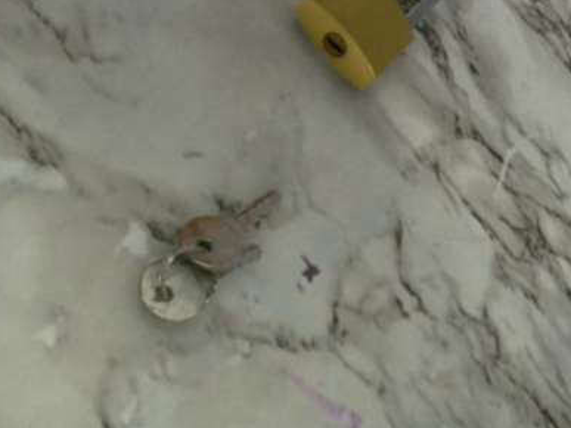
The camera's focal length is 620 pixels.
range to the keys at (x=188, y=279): 0.14 m
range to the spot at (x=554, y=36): 0.25 m
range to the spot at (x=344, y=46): 0.18 m
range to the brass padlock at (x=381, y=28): 0.18 m
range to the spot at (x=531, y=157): 0.22 m
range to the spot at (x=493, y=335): 0.19 m
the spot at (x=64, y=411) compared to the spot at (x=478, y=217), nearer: The spot at (x=64, y=411)
